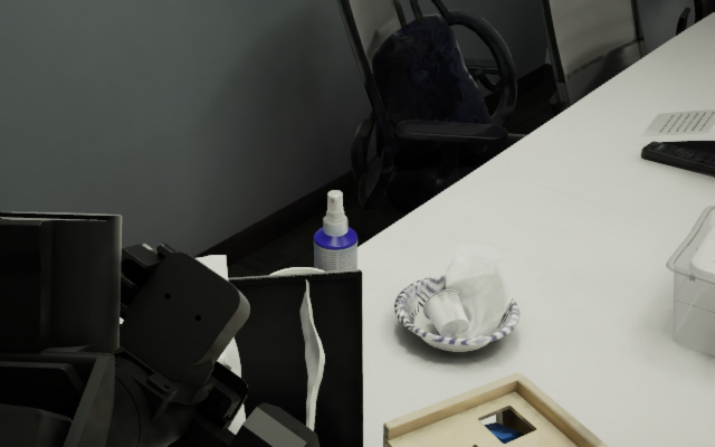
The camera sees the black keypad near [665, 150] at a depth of 1.49 metres.
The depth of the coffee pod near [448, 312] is 1.00 metres.
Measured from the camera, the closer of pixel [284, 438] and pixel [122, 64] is pixel [284, 438].
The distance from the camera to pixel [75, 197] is 2.00 metres.
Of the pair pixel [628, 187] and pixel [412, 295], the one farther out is pixel [628, 187].
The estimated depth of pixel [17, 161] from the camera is 1.84 metres.
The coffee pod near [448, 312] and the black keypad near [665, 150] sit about 0.70 metres from each other.
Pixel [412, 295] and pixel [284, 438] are 0.62 metres apart.
